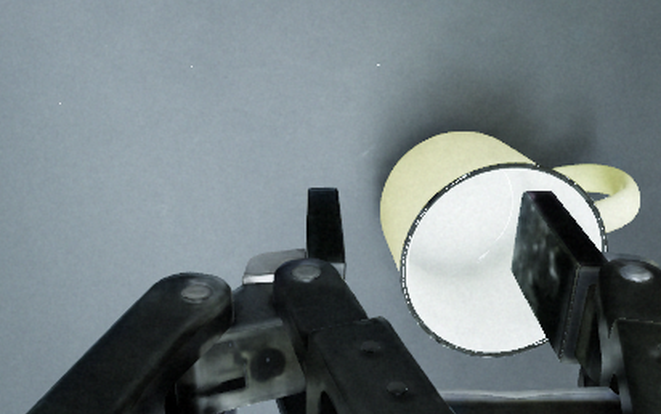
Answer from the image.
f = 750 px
- camera to point (364, 12) distance pls
Measure in mm. Digits only.
= 380
- In this picture, how far from the camera is point (98, 393)? Measure in mm. Digits only.
= 97
- depth of point (222, 137) relative to point (499, 162), how much more
Measure in mm. Digits only.
= 57
- Work out which of point (559, 331) and point (594, 190) is closer to the camera.
= point (559, 331)
- please estimate depth for point (530, 166)
Measure in mm. Digits only.
= 326
- Length of the straight line joining point (499, 162) and point (559, 331)? Measure in mm. Digits only.
= 198
